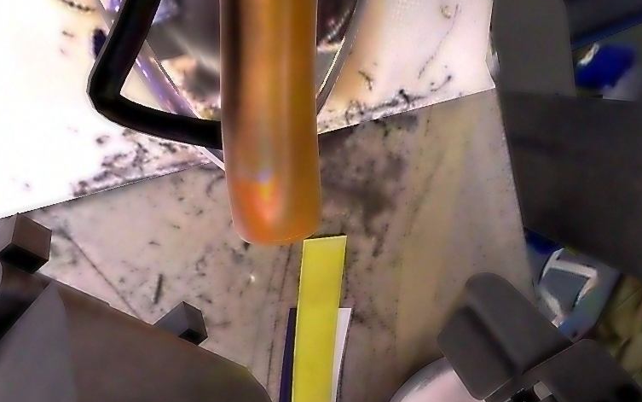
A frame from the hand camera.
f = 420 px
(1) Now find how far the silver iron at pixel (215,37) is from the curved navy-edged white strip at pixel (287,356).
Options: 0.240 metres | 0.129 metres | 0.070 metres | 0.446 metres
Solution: 0.240 metres
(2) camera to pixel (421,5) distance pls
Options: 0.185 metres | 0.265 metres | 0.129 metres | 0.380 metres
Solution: 0.265 metres
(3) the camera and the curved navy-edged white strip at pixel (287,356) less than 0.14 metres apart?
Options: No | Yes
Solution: No
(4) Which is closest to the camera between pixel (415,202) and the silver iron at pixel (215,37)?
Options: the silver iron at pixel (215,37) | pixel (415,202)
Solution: the silver iron at pixel (215,37)
